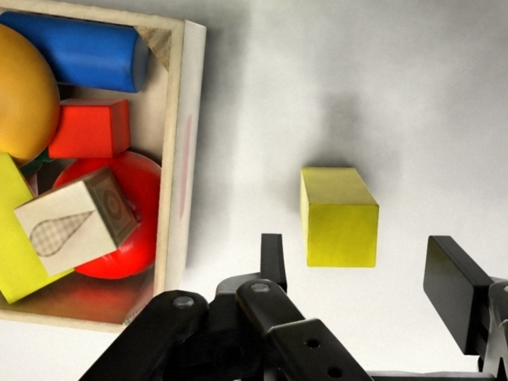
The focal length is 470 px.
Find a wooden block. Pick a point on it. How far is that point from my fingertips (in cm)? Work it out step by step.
Where the fingertips would meet: pixel (351, 256), depth: about 16.9 cm
Wooden block: pixel (90, 203), depth: about 17.6 cm
Ahead = object depth - fingertip depth = 17.6 - 16.9 = 0.7 cm
Right of the fingertips: about -9.6 cm
Down from the fingertips: about -1.8 cm
Straight-line distance = sqrt(ahead^2 + right^2 + down^2) = sqrt(0.7^2 + (-9.6)^2 + (-1.8)^2) = 9.8 cm
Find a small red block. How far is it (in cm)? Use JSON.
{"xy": [73, 136], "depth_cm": 21.1}
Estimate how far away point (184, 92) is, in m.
0.189
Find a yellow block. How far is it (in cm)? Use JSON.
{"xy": [335, 217], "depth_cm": 19.3}
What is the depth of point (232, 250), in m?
0.261
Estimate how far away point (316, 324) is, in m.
0.097
